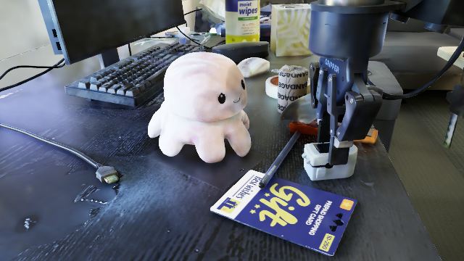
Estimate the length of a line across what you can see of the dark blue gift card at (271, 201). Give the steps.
True span ~ 13.1 cm
Edges: (232, 187), (344, 229)
Apparent span = sqrt((344 - 232)**2 + (229 - 187)**2) = 120 px
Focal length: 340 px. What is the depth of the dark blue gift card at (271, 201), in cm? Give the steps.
Depth = focal length * true span / apparent span = 340 * 13.1 / 120 = 37.1 cm
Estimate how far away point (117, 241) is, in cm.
32.6
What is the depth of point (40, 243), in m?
0.328
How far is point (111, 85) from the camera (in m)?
0.662
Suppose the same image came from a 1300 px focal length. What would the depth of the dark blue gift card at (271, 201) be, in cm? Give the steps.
Depth = focal length * true span / apparent span = 1300 * 13.1 / 120 = 141.9 cm
